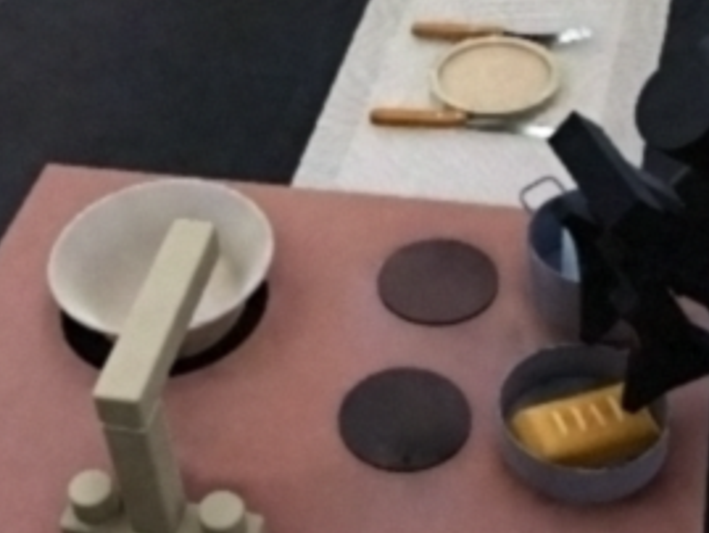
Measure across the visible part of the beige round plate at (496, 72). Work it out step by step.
Physical span ≈ 12.9 cm
Edge pixels: (427, 77), (560, 77)
Apparent span = 560 − 427 = 133 px
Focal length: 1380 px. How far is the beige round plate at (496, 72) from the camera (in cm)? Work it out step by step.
Depth = focal length × physical span ÷ apparent span = 1380 × 12.9 ÷ 133 = 133.8 cm
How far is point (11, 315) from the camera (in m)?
1.167
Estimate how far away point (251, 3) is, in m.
1.557
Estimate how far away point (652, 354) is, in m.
0.869
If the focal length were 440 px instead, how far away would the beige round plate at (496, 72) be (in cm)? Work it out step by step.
Depth = focal length × physical span ÷ apparent span = 440 × 12.9 ÷ 133 = 42.7 cm
